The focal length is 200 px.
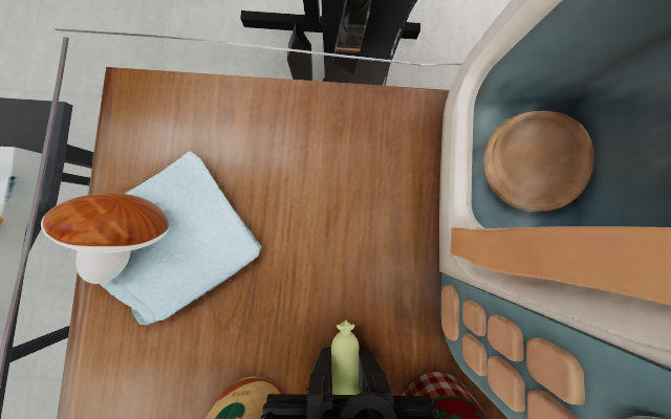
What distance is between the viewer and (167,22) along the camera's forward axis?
0.927m

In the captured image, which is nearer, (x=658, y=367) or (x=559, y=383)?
(x=658, y=367)

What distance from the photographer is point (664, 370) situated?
0.056 meters

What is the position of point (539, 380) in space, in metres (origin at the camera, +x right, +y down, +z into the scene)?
(0.085, 0.072, 0.085)

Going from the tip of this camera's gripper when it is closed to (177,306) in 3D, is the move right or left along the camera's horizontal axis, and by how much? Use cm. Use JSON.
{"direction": "left", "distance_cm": 13.3}

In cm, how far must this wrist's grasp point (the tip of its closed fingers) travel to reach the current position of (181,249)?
15.9

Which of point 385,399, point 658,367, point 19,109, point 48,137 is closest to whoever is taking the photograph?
point 658,367

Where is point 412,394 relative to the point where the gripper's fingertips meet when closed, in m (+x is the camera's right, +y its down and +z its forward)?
(0.053, 0.023, -0.004)

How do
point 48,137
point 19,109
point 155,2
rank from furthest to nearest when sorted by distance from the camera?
1. point 155,2
2. point 19,109
3. point 48,137

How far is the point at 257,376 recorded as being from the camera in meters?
0.166

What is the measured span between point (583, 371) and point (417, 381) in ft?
0.405

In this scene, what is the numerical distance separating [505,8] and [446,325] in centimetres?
20.9

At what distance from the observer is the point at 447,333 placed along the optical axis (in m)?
0.152

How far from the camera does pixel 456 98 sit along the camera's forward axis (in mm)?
162

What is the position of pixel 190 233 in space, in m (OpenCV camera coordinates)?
(-0.119, 0.019, 0.165)

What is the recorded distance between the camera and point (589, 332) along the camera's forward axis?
7.3cm

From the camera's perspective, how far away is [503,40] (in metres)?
0.122

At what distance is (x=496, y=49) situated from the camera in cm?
12.8

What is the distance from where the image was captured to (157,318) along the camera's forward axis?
160 millimetres

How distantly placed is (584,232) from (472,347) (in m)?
0.098

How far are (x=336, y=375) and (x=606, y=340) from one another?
5.63 inches

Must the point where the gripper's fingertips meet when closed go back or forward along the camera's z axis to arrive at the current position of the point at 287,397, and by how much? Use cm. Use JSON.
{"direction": "back", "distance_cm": 4.0}

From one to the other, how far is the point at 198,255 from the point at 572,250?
21.5 centimetres

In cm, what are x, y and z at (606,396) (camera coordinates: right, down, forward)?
(9.1, 6.3, 6.7)

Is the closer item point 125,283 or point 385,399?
point 385,399

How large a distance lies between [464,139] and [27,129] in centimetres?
43.9

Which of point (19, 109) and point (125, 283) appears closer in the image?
point (125, 283)
